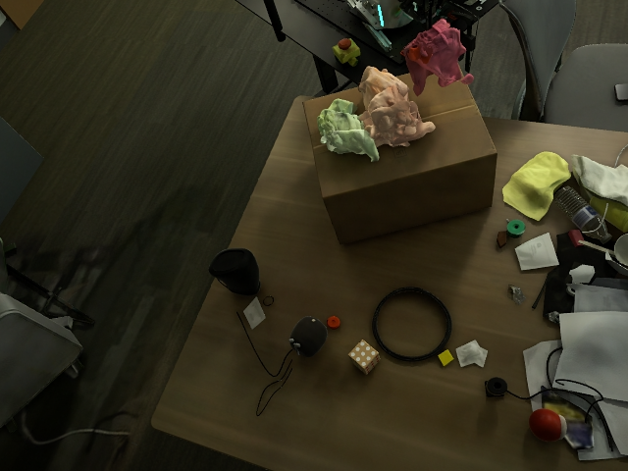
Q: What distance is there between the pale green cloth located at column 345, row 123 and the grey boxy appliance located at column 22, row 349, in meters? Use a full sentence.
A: distance from the pale green cloth located at column 345, row 123 to the grey boxy appliance located at column 22, row 349 is roughly 1.63 metres
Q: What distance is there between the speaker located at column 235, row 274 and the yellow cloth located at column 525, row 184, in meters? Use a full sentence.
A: distance from the speaker located at column 235, row 274 to the yellow cloth located at column 525, row 184 is roughly 0.87 metres
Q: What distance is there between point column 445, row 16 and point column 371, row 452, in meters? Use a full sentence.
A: distance from point column 445, row 16 to point column 371, row 452 is roughly 1.42 metres
